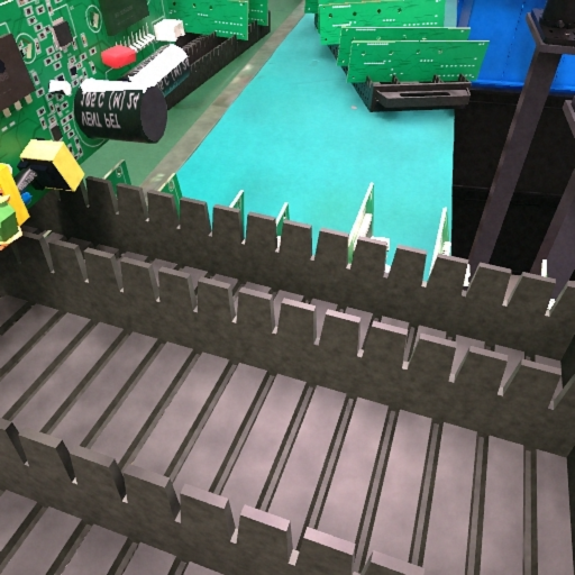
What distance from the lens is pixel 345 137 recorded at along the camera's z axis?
2.232 ft

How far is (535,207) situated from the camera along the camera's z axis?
4.714 ft

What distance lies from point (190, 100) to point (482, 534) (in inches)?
29.62

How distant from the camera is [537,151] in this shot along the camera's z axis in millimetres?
1335

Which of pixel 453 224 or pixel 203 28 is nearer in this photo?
pixel 203 28

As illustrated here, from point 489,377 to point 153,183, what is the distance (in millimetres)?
506

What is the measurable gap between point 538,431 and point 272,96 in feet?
2.323

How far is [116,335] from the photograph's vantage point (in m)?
0.178

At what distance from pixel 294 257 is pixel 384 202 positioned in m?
0.402

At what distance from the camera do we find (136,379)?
166 millimetres

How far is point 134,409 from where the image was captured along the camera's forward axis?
0.156 meters

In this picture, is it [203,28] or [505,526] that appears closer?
[505,526]

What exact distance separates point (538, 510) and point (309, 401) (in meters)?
0.066

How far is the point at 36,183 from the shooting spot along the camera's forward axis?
0.175 m

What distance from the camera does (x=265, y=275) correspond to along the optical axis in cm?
19.6

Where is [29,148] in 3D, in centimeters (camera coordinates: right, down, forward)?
(-8.2, -4.4, 17.0)

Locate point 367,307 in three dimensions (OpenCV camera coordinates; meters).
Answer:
(0.028, 0.007, 0.189)

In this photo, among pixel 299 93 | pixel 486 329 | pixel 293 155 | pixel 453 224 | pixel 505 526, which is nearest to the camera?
pixel 505 526

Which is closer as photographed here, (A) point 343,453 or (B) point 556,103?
(A) point 343,453

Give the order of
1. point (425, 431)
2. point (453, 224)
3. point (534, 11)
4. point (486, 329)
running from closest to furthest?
point (425, 431) < point (486, 329) < point (534, 11) < point (453, 224)

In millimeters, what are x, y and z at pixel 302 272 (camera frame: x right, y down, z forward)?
(5, -5, 190)

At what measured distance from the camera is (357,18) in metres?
0.839

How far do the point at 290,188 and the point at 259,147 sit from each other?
9.9 centimetres
